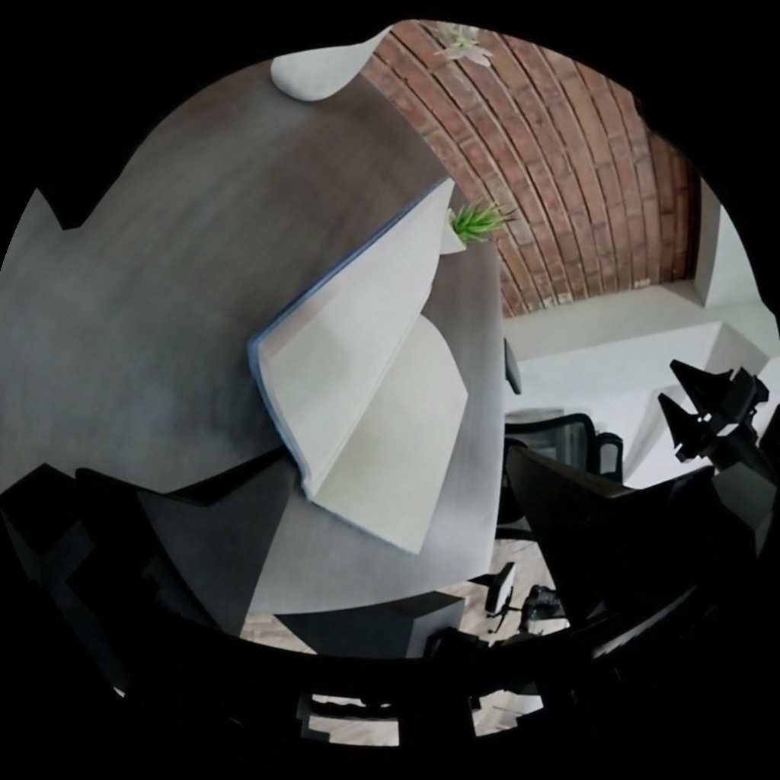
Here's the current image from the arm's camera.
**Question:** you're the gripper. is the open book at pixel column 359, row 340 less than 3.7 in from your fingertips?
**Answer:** yep

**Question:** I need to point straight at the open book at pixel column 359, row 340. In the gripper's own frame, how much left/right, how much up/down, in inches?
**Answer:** left: 0.7 in and up: 1.8 in

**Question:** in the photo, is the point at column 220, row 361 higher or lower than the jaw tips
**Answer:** higher

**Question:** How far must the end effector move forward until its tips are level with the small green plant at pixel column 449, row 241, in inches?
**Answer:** 11.9 in

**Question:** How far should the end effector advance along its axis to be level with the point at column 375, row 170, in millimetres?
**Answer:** 284 mm

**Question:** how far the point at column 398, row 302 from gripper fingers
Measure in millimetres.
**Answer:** 88 mm

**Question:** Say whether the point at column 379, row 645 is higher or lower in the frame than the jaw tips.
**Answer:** lower

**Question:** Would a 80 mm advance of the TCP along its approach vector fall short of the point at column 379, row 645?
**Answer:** nope

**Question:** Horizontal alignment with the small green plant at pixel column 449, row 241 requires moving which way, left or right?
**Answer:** right

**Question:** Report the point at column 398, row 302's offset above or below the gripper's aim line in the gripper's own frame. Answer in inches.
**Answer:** up: 2.4 in

